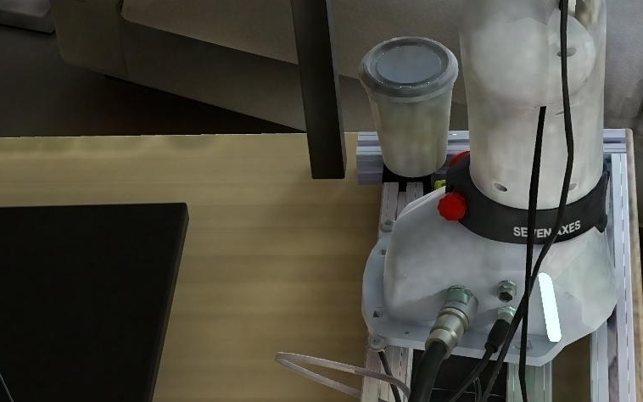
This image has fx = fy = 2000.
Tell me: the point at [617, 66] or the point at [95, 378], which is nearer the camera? The point at [95, 378]
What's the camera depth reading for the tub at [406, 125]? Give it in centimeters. Around 186 cm
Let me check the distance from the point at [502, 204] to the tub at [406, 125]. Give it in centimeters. Around 25 cm
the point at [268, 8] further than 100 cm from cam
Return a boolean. True
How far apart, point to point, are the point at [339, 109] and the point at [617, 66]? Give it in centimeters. Around 92 cm
